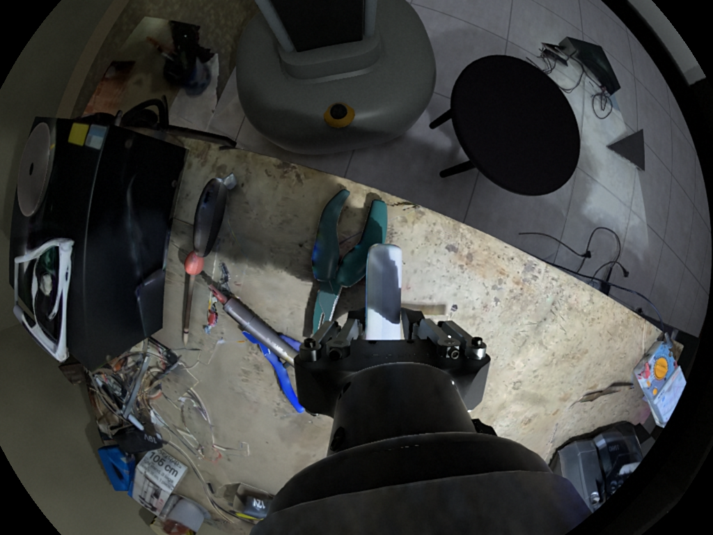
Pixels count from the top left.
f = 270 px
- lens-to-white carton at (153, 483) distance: 26.4 cm
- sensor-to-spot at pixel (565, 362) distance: 27.7 cm
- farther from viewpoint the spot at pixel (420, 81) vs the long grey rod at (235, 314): the spot at pixel (420, 81)
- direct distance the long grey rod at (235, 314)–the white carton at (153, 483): 38.4 cm
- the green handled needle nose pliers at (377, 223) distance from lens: 24.5 cm
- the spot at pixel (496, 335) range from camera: 27.4 cm
